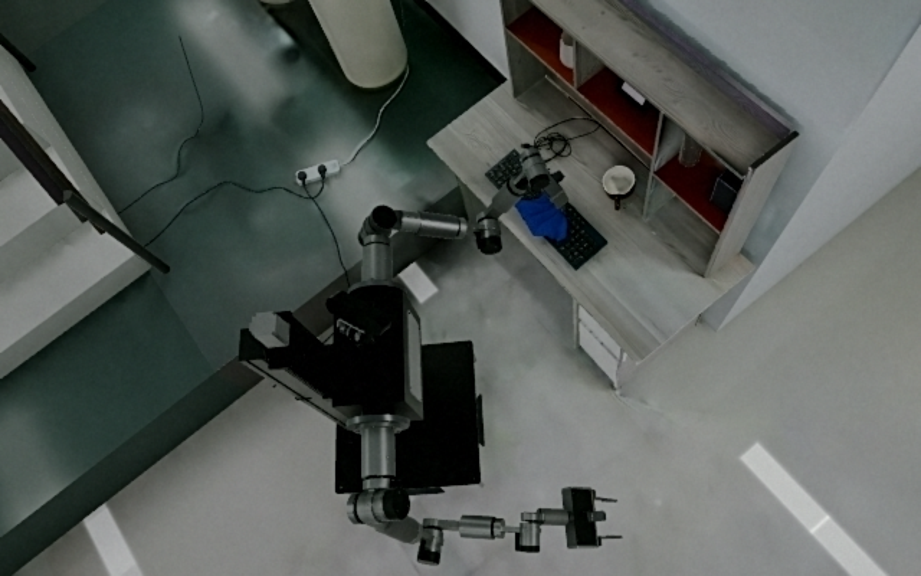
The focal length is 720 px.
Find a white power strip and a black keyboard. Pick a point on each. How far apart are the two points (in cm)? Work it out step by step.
White power strip: pixel (301, 174), depth ≈ 291.5 cm
Black keyboard: pixel (576, 254), depth ≈ 217.1 cm
Offset in the image plane ≈ 105.8 cm
Depth offset = 291.5 - 217.1 = 74.4 cm
Total distance = √(offset in the image plane² + depth offset²) = √(105.8² + 74.4²) = 129.3 cm
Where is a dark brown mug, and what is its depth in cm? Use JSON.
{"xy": [622, 177], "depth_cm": 225.2}
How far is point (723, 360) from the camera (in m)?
2.724
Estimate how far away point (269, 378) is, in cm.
184.1
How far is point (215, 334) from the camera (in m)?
2.755
